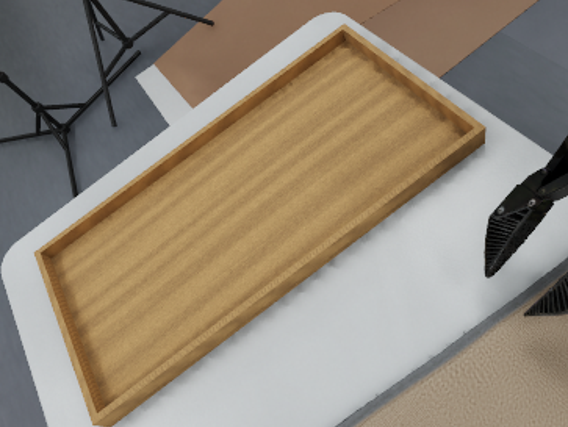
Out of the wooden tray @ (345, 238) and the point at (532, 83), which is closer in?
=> The wooden tray @ (345, 238).
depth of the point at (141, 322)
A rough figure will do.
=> Roughly 50 centimeters.
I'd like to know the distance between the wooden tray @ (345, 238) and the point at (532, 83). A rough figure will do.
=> Roughly 131 centimeters.
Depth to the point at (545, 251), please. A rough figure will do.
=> Roughly 39 centimeters.
